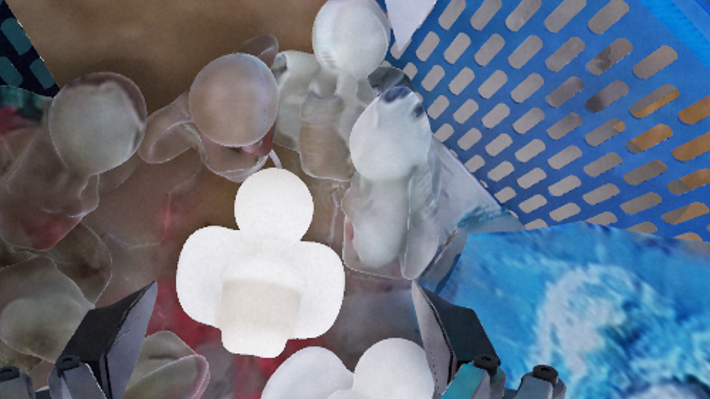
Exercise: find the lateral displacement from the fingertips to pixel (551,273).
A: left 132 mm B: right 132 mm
B
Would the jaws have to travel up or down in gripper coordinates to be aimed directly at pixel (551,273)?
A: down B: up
A
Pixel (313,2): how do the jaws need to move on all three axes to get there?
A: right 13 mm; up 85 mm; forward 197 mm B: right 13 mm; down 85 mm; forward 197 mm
A
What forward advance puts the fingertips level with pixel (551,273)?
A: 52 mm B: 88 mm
B
